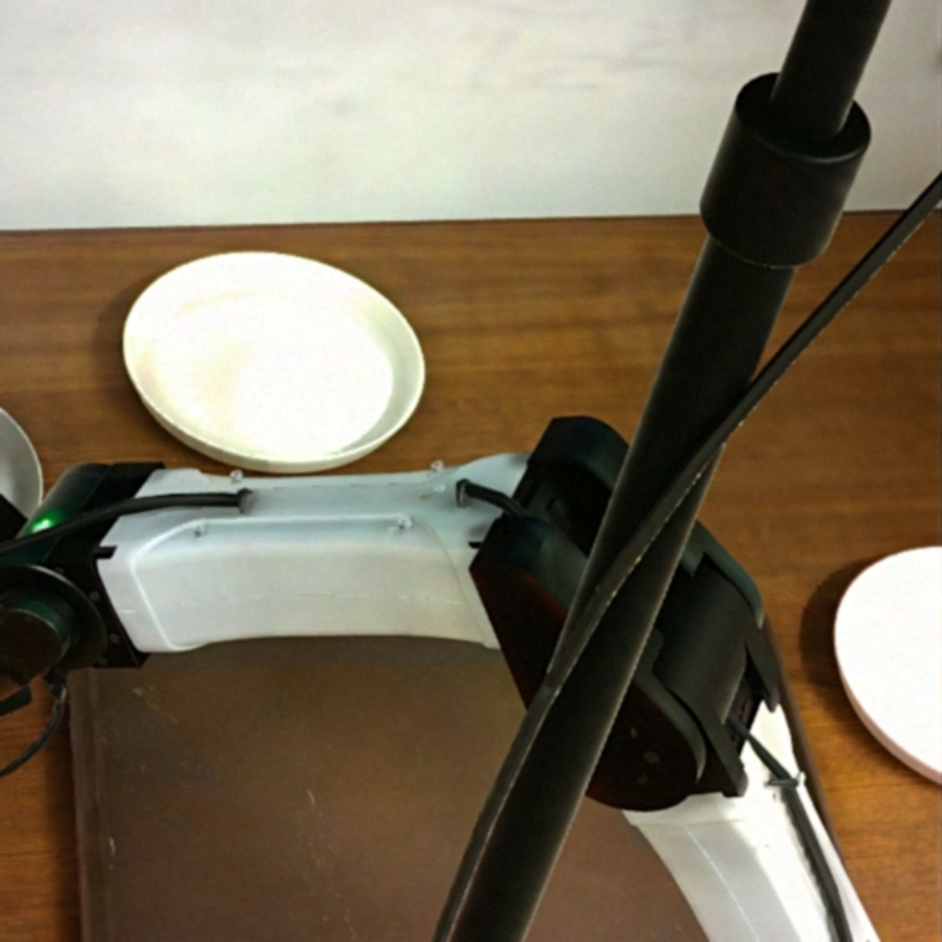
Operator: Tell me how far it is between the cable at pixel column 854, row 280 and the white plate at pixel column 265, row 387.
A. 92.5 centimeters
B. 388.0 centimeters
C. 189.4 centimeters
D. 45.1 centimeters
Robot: A
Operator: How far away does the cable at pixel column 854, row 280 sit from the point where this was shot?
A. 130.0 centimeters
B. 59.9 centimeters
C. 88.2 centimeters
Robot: B
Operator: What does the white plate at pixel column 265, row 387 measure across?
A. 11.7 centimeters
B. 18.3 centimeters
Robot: B
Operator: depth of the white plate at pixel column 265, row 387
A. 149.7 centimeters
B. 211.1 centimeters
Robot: A
